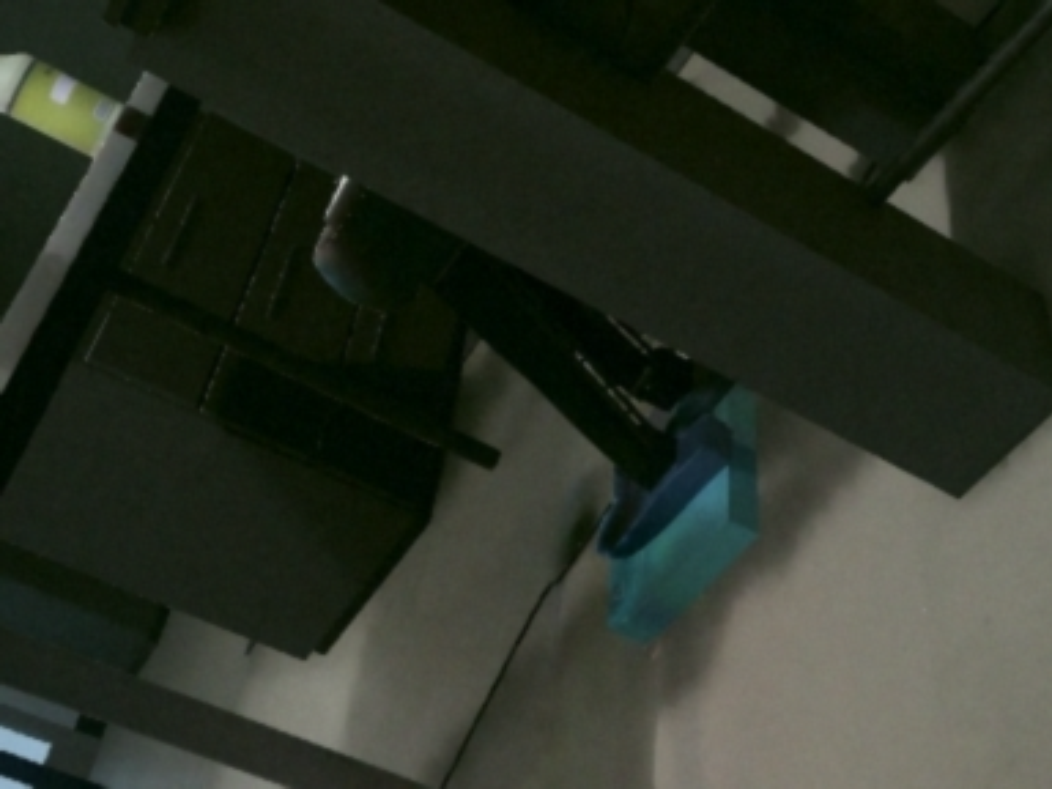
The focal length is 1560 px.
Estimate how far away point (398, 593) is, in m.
2.856
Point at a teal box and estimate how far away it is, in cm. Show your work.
Position in the image: (634, 582)
Opposite edges: (624, 636), (755, 443)
Span in the image = sqrt((755 - 624)**2 + (636 - 443)**2) = 233 px
Physical span ~ 26.6 cm
Depth = focal length * physical span / span in the image = 1560 * 26.6 / 233 = 178.1 cm
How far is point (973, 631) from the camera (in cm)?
124.7
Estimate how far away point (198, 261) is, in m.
2.928
